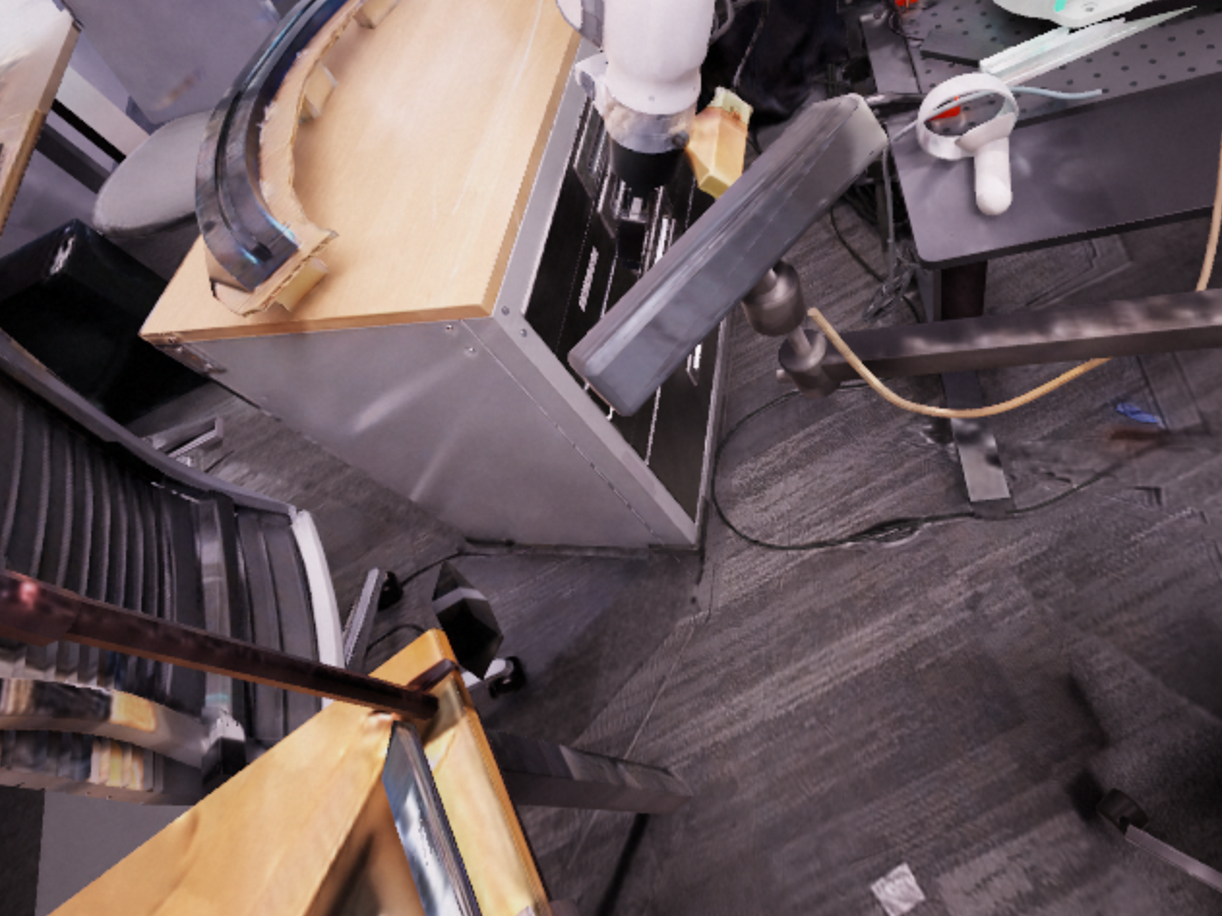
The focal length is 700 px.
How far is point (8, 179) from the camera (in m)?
1.694
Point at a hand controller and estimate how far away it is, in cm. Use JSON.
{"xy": [998, 181], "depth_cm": 66.8}
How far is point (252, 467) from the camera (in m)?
1.913
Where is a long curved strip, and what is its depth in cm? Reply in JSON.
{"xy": [237, 150], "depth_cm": 78.8}
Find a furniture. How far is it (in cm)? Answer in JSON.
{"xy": [556, 243], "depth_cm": 78.0}
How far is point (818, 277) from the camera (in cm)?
165.0
